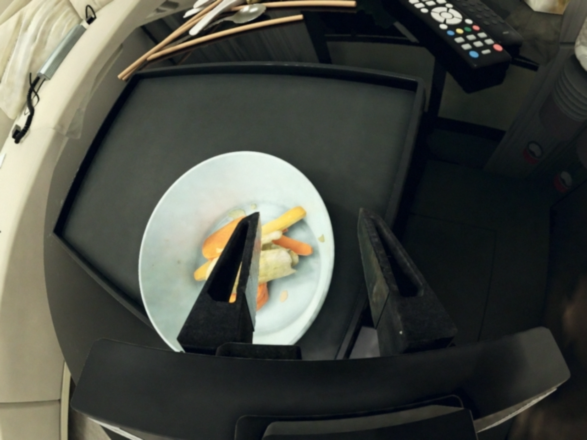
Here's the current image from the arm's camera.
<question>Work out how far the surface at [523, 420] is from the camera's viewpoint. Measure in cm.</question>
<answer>10.4</answer>
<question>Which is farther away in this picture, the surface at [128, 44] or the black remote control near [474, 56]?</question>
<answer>surface at [128, 44]</answer>
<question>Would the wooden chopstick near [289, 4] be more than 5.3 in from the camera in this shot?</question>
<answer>yes</answer>
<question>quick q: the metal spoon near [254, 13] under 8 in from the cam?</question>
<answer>no</answer>
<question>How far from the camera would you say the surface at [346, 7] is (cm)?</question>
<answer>25.1</answer>
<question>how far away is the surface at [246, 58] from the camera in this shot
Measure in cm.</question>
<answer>26.3</answer>
